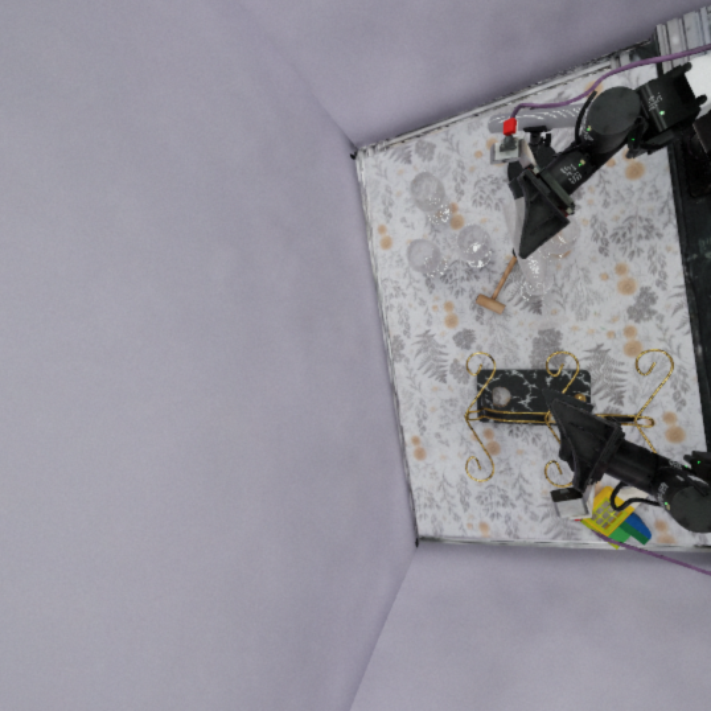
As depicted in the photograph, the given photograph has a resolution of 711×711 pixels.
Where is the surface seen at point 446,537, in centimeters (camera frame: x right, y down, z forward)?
(27.8, 52.3, 106.3)

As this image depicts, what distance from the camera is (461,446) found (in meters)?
1.016

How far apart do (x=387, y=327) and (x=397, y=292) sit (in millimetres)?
104

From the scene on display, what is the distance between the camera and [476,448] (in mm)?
1001

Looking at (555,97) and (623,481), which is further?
(555,97)

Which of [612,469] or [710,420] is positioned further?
[710,420]

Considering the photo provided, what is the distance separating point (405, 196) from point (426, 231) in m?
0.119

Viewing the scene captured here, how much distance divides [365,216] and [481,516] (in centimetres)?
91.3

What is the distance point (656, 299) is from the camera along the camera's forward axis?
0.814 metres

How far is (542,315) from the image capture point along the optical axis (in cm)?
91.2

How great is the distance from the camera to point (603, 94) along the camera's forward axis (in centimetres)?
44.6

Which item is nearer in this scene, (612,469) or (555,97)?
(612,469)

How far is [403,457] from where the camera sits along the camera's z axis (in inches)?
43.34

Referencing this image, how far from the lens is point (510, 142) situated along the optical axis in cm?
53.4

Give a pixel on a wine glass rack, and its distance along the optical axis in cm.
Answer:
(530,383), 91.6 cm

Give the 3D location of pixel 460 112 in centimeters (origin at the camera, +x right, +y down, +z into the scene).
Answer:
(30.1, -65.9, 99.3)

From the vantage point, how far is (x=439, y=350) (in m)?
1.023

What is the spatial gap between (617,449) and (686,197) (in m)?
0.673
